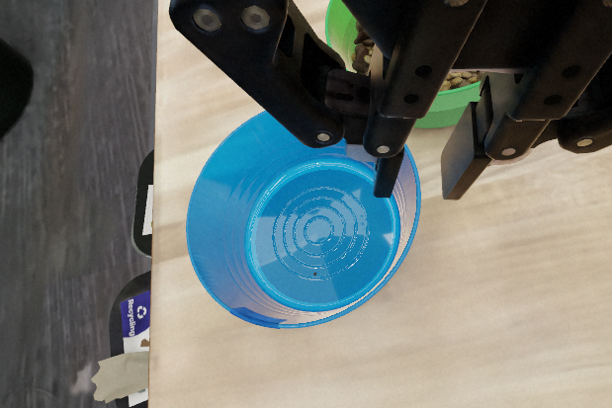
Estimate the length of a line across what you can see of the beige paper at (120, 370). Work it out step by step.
Real span ~ 8.1 cm
Endpoints: (115, 355), (128, 394)
Apparent span = sqrt((128 - 115)**2 + (394 - 355)**2) = 41 px
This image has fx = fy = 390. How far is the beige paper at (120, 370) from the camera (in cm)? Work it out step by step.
Distance from the camera = focal length * real span / apparent span = 390 * 8.1 / 41 = 77.0 cm
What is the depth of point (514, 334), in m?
0.187
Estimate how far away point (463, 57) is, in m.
0.087
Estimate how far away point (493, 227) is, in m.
0.206
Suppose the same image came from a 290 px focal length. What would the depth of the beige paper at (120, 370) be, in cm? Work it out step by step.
Distance from the camera = focal length * real span / apparent span = 290 * 8.1 / 41 = 57.3 cm
